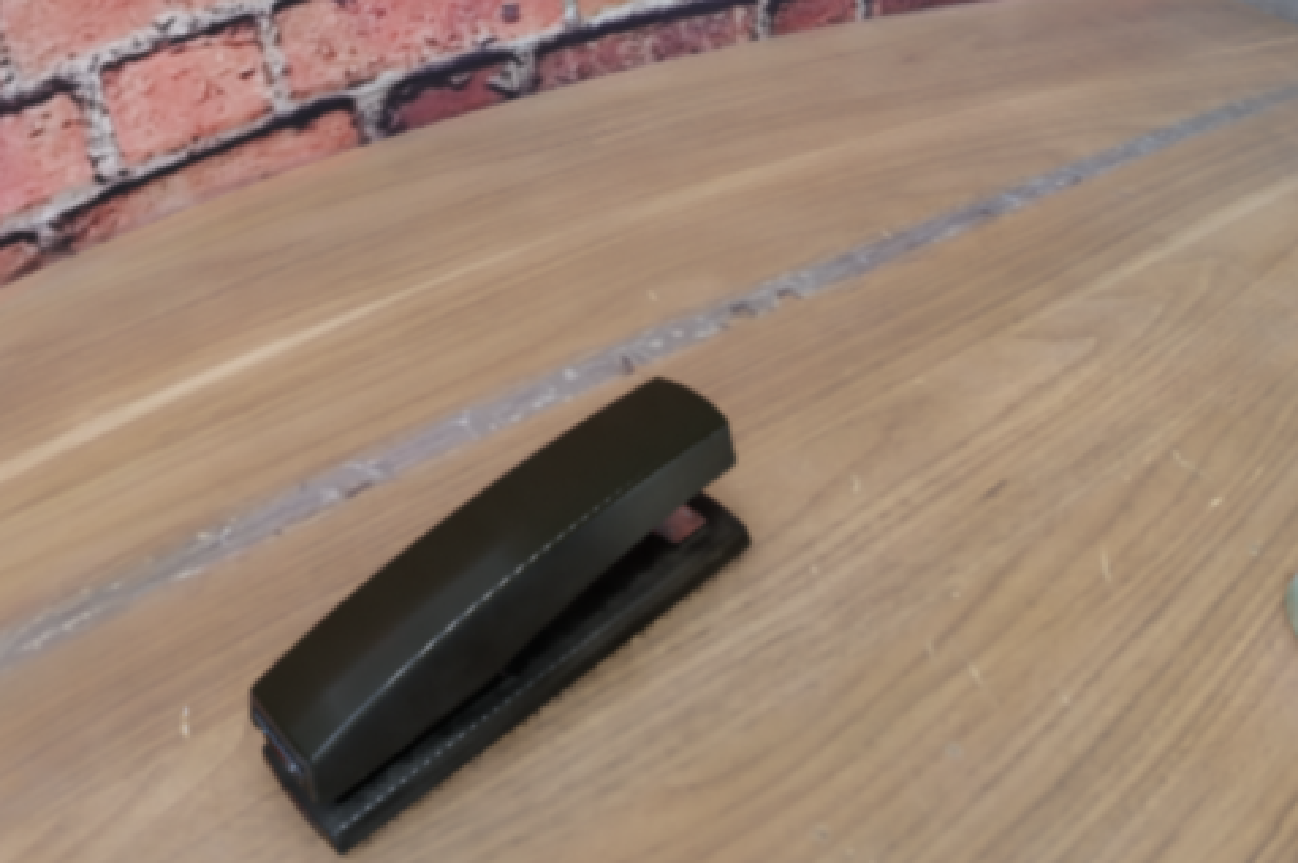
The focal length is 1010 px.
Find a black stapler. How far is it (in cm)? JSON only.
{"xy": [430, 696], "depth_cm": 23.9}
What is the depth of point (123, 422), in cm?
37.4
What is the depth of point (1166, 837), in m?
0.232
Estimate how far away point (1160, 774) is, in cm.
24.5
